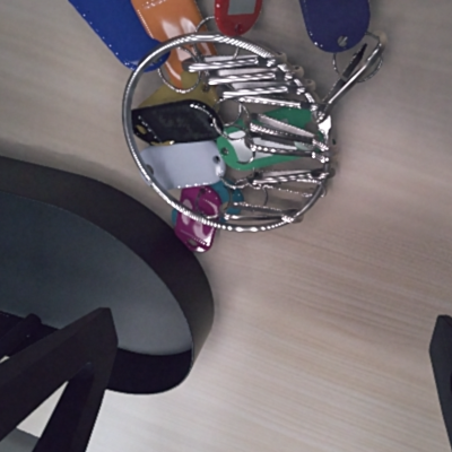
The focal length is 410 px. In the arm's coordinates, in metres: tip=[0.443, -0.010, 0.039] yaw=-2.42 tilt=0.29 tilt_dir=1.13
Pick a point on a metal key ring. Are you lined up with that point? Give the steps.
Metal key ring: at (173, 128)
Where the gripper would land: (325, 193)
Gap right in the image ≈ -0.067 m
Gap up in the image ≈ 0.022 m
Image right, in the arm's axes = (cos(yaw), sin(yaw)) = (cos(-2.42), sin(-2.42)) = (-0.751, -0.661)
Image up, in the arm's axes = (-sin(yaw), cos(yaw)) = (0.661, -0.751)
Move = gap right * image right + gap up * image up = -0.067 * (-0.751, -0.661) + 0.022 * (0.661, -0.751) = (0.065, 0.028) m
New position = tip + move = (0.443, -0.010) + (0.065, 0.028) = (0.508, 0.018) m
Distance to move = sqrt(0.065^2 + 0.028^2) = 0.071 m
Lined up (within 0.02 m)? 0.071 >= 0.02, so no
